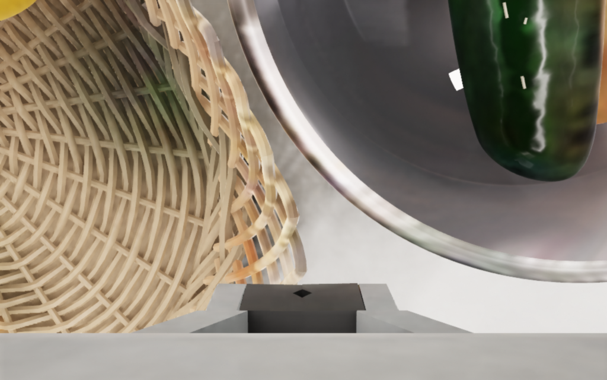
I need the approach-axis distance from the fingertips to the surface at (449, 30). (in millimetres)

117 millimetres

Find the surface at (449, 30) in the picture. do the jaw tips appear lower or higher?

lower

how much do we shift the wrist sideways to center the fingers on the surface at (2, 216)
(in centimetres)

left 11.2 centimetres

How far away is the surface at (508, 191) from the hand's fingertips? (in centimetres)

11.6 centimetres

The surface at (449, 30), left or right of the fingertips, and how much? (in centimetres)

right 4.9 centimetres

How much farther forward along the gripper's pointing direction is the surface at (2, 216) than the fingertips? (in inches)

5.2 inches

